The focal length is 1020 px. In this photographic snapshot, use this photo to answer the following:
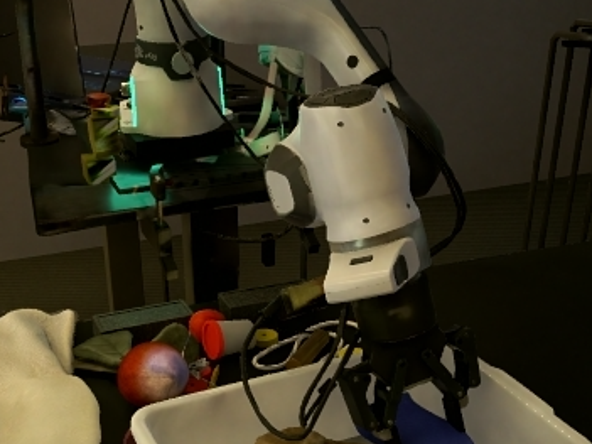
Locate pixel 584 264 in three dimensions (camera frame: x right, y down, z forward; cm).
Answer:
(41.5, 6.3, 150.9)

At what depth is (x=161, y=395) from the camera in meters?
1.104

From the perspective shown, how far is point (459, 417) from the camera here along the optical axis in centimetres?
99.6

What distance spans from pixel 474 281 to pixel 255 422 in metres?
0.545

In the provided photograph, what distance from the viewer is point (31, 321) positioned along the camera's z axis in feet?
4.162

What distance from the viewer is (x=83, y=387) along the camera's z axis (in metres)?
1.096

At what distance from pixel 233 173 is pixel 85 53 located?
0.985m

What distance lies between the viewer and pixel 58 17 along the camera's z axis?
6.165 feet

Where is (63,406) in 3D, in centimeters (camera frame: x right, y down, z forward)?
(-24.7, 19.4, 105.5)

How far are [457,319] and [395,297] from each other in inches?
17.00

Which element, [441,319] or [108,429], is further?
[441,319]

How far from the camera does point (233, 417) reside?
0.999 meters

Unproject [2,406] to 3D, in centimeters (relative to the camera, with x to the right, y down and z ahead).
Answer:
(-32.6, 20.4, 110.1)

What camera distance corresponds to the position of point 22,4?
1646 millimetres

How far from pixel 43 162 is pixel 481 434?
907 millimetres

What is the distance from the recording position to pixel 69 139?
1759 mm

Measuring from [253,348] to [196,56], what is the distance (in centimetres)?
51.0

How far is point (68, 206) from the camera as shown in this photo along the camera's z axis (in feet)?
4.761

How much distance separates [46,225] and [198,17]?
1.486 ft
